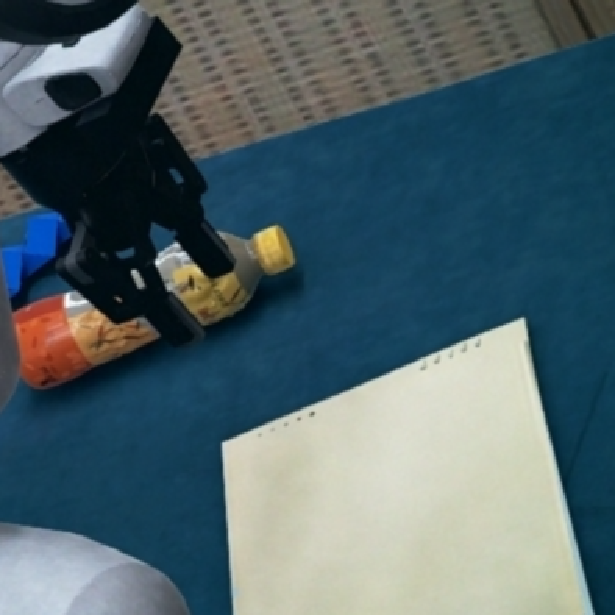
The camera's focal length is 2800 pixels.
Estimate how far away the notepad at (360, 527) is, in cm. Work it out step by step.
Real size ~ 21.9 cm
Edges: (229, 559), (560, 481)
Apparent size = sqrt((560 - 229)**2 + (559 - 481)**2) = 340 px
Distance = focal length * real size / apparent size = 2800 * 21.9 / 340 = 180.4 cm
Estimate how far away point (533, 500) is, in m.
1.662
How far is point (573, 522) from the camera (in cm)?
164.1
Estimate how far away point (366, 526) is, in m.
1.719
